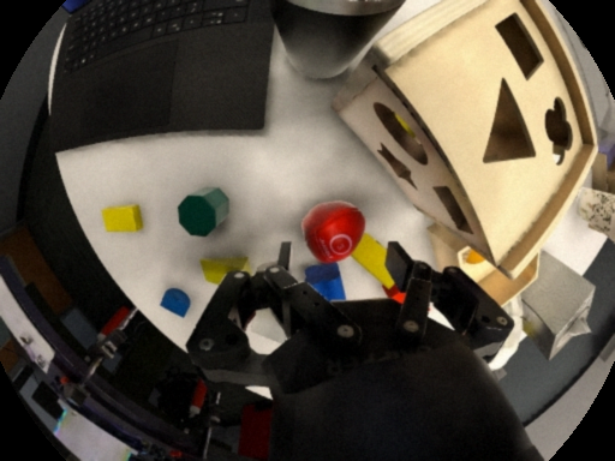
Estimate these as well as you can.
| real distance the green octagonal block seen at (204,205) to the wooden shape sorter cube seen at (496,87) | 21.5 cm |
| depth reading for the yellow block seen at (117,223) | 21.1 cm |
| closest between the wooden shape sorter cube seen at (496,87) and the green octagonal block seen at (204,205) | the wooden shape sorter cube |
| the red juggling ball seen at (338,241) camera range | 17.9 cm |
